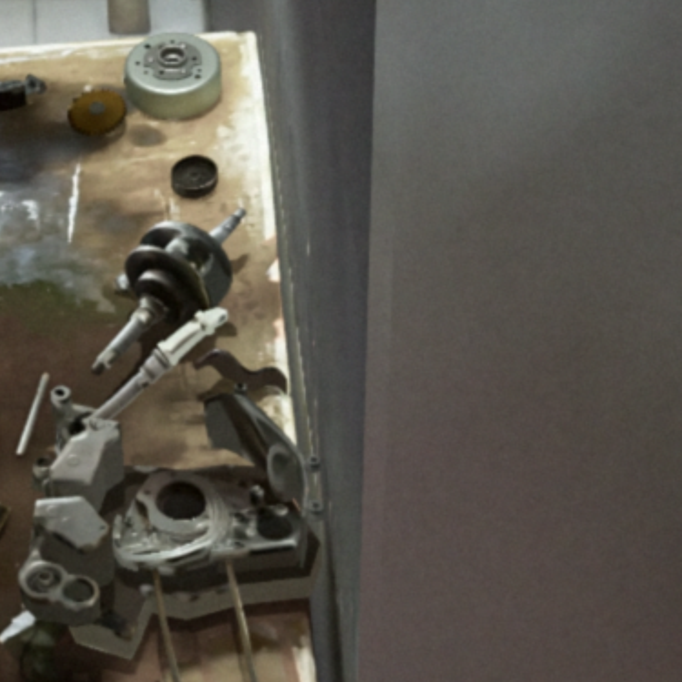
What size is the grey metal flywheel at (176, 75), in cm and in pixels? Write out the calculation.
True span ~ 10.6 cm
Edge pixels: (123, 75), (221, 75)
Apparent span = 221 - 123 = 98 px
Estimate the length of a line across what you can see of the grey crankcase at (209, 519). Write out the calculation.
True span ~ 25.9 cm
Edge pixels: (44, 497), (314, 533)
Apparent span = sqrt((314 - 44)**2 + (533 - 497)**2) = 272 px
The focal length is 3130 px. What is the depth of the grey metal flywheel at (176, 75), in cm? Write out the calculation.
Distance from the camera = focal length * true span / apparent span = 3130 * 10.6 / 98 = 338.6 cm
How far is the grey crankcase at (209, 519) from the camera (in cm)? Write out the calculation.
Distance from the camera = focal length * true span / apparent span = 3130 * 25.9 / 272 = 298.0 cm
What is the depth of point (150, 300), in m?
3.13
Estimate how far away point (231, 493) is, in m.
3.00
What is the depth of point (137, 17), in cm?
460.6
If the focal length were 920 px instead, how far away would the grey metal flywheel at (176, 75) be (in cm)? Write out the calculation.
Distance from the camera = focal length * true span / apparent span = 920 * 10.6 / 98 = 99.5 cm
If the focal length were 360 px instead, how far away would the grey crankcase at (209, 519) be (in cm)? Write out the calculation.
Distance from the camera = focal length * true span / apparent span = 360 * 25.9 / 272 = 34.3 cm
